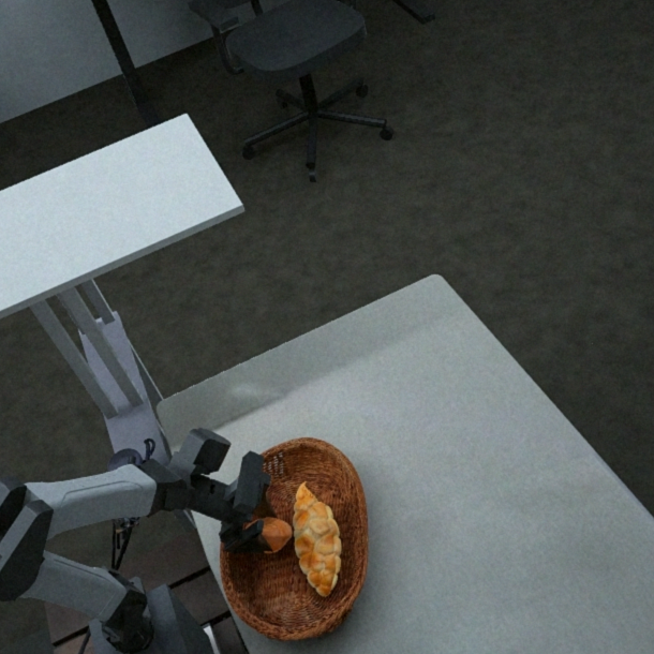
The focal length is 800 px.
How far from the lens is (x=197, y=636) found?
141.4 centimetres

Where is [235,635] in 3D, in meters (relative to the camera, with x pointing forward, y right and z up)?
(1.534, -0.176, -0.592)

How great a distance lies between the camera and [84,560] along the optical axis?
2.338m

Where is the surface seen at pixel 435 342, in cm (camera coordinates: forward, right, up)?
(158.1, 21.5, -3.1)

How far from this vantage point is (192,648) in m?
1.321

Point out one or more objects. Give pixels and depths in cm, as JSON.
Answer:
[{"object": "golden braided bread", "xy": [318, 519], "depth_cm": 132.3}, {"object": "round orange bread roll", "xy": [277, 529], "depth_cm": 131.4}]

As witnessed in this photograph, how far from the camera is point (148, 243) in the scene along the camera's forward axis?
1.376 meters

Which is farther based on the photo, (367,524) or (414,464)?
(414,464)

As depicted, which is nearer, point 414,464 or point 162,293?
point 414,464

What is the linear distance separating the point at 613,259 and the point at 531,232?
31.0 centimetres

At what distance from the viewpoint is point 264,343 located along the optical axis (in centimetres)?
277.0

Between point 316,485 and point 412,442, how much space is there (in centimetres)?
18.7

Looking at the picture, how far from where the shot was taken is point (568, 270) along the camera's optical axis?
271.0cm

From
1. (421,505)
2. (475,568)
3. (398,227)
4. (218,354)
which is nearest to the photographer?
(475,568)

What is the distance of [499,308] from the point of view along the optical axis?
2662 millimetres

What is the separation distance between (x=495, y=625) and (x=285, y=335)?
5.529 ft

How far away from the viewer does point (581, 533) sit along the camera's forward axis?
1261 mm

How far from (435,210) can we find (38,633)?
195.8cm
